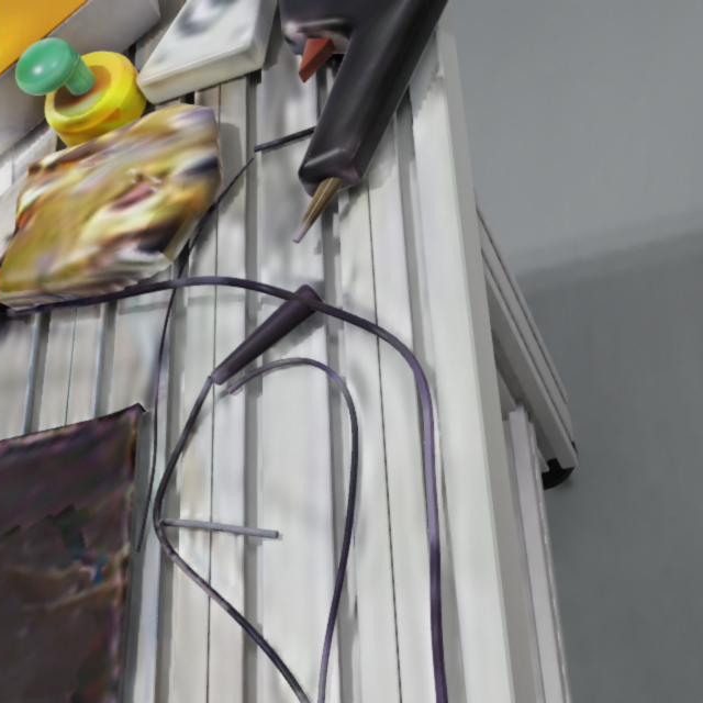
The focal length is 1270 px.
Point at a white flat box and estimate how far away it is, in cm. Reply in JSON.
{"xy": [186, 62], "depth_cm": 76.0}
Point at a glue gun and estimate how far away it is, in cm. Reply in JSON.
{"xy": [367, 113], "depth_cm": 66.4}
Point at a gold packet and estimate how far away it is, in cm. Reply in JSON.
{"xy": [56, 241], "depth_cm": 70.3}
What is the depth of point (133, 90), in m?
0.778
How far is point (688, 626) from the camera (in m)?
1.209
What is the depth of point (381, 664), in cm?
53.5
